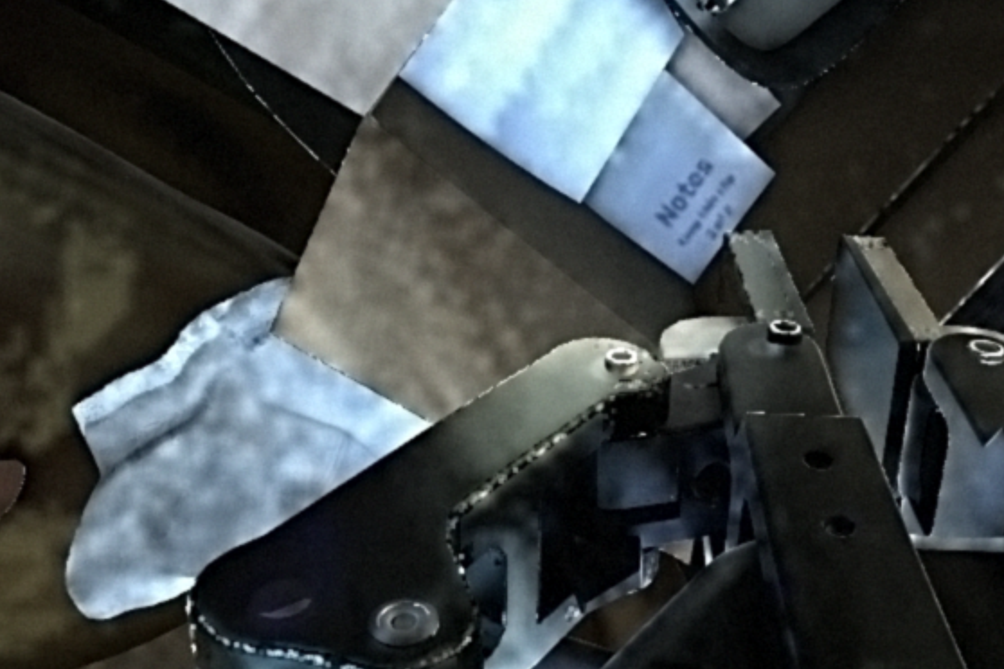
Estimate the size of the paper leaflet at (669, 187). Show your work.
Actual size: about 7.9 cm
Edges: (632, 239), (719, 121)
Size in pixels = sqrt((719 - 632)^2 + (239 - 121)^2) = 147 px
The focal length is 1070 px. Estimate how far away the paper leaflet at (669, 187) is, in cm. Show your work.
Distance from the camera = focal length * actual size / size in pixels = 1070 * 7.9 / 147 = 57.5 cm
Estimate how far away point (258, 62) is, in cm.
58.3
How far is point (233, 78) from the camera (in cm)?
104.2
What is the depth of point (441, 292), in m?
0.441
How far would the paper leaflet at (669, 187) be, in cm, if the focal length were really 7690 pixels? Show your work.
Distance from the camera = focal length * actual size / size in pixels = 7690 * 7.9 / 147 = 413.3 cm
